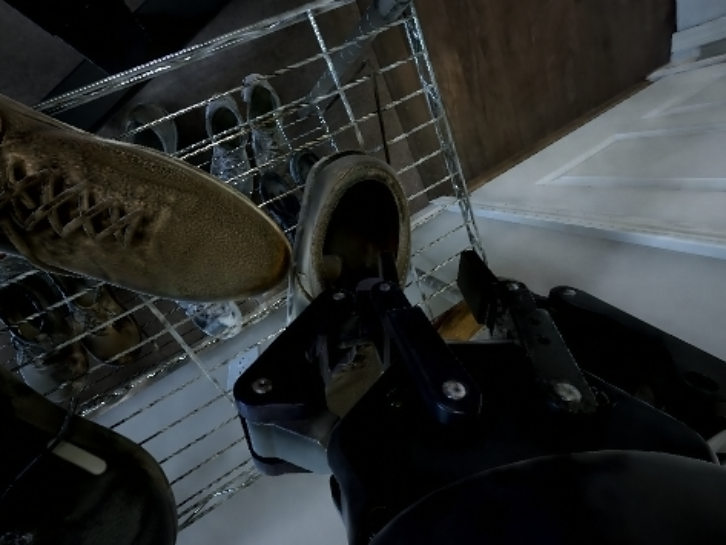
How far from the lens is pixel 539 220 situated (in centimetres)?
61.7

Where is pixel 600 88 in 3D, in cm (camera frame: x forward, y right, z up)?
(109.1, 84.8, 65.8)

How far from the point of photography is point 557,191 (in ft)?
2.401

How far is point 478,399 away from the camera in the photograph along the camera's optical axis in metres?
0.070

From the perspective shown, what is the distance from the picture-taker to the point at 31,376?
57.4 centimetres

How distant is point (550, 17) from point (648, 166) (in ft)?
2.119

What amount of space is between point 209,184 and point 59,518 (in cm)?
26.8

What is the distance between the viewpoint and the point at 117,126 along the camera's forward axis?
67.5 centimetres

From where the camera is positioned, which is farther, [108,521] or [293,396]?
[108,521]

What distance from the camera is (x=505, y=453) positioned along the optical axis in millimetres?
66

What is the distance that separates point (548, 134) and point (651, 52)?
0.524m

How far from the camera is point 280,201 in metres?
0.663

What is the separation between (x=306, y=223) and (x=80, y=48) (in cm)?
46.5

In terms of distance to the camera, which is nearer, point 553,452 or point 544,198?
point 553,452

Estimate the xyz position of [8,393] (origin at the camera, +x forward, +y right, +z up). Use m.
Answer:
(0.236, -0.269, -0.092)

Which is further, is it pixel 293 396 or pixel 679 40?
pixel 679 40

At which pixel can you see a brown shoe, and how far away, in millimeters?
(82,206), 162 millimeters

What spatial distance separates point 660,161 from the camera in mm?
643
